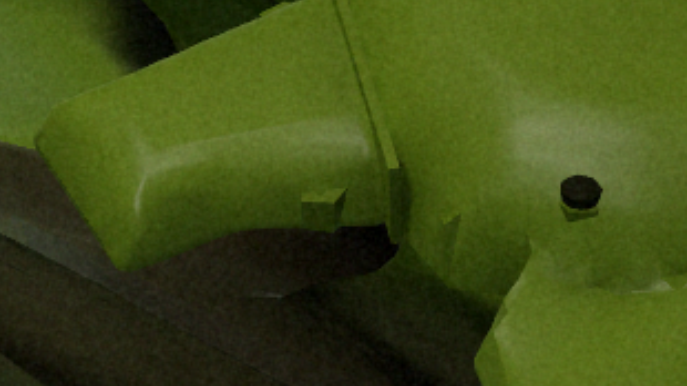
Operator: Give the depth of the spot at pixel 302,56 relative to the camera. Measure in cm.
Robot: 32.8
Operator: Along the viewing direction, how far away is the spot at pixel 349,134? Measure in cm.
Robot: 31.8
Operator: How far is the spot at pixel 202,336 from where the picture was taken? Measure in cm.
Robot: 35.4
Operator: Say the depth of the spot at pixel 557,209. Measure in cm.
Robot: 30.4
Operator: How far does the spot at pixel 457,207 lie from the point of view of this shot? Measure in cm.
Robot: 30.8
